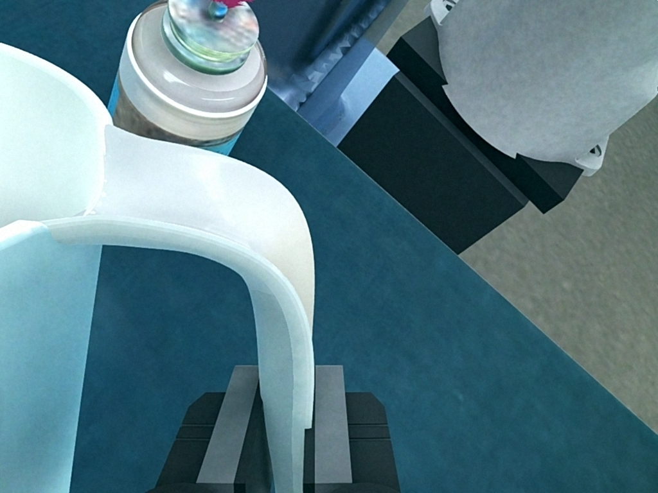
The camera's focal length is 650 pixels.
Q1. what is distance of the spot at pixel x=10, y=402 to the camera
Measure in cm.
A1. Maybe 8.6cm.

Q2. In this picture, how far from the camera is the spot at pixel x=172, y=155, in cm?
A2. About 9.8cm from the camera.

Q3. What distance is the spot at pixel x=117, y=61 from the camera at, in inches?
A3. Somewhere near 15.1in.

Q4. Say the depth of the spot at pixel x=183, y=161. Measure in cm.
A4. It's about 9.8cm away.

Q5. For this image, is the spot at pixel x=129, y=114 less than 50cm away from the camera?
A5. yes

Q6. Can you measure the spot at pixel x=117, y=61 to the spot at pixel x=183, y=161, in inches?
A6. Approximately 12.5in.

